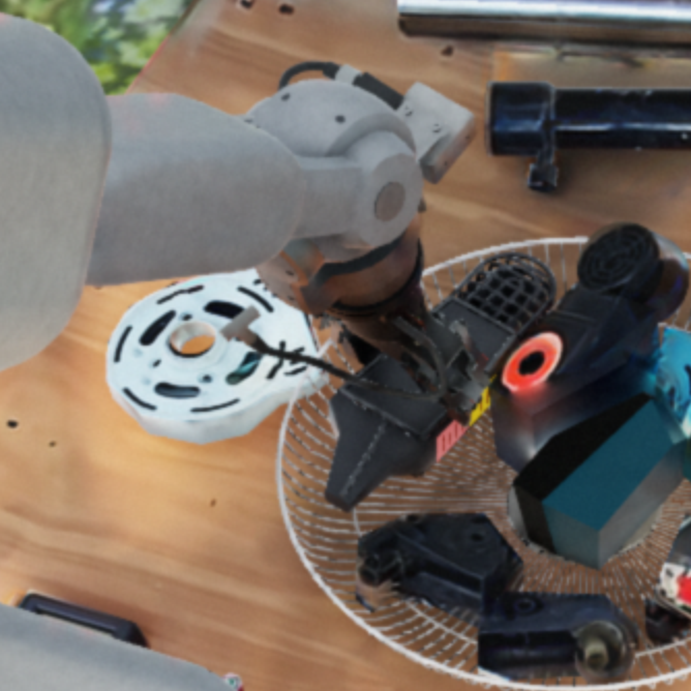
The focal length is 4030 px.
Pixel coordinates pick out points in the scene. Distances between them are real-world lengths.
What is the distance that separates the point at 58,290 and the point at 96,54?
223.6cm

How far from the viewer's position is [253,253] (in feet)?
6.707

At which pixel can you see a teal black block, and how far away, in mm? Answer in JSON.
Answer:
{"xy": [582, 493], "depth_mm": 2326}

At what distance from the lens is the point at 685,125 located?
2576 millimetres

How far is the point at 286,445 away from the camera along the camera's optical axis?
7.931ft

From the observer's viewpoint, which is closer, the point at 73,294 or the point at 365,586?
the point at 73,294

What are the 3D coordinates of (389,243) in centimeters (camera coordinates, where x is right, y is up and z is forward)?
(2.4, 5.5, 217.1)

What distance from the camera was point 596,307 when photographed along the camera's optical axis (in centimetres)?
240.6

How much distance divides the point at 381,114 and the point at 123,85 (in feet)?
4.595

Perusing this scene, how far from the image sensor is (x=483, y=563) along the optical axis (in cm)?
233.7

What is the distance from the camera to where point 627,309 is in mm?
2399

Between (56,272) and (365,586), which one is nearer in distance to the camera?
(56,272)

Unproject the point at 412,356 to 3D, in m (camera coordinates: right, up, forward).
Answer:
(0.038, -0.006, 2.294)

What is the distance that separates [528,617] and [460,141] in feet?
0.950

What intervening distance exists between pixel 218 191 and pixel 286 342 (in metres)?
0.504

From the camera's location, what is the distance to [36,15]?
3569 mm

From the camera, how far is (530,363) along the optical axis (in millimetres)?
2396
